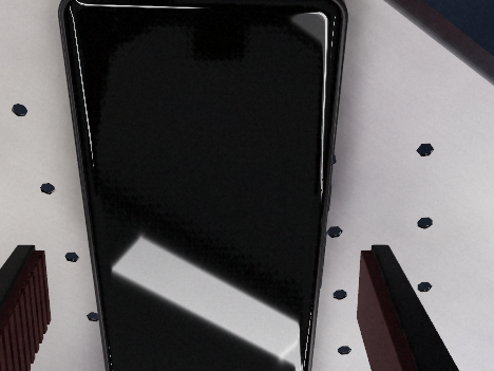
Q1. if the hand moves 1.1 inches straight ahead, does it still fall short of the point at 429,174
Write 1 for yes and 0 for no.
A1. 0

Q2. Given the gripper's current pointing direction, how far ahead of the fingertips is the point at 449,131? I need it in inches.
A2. 0.5 inches

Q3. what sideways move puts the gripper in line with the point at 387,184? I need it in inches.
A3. right: 2.1 inches

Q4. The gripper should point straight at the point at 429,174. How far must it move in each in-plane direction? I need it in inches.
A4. right: 2.6 inches / up: 0.8 inches

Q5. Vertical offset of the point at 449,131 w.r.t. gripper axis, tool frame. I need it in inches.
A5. up: 1.4 inches

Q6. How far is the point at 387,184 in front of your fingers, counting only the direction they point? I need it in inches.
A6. 0.7 inches

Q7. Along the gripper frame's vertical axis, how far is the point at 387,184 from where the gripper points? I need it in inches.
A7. up: 0.6 inches

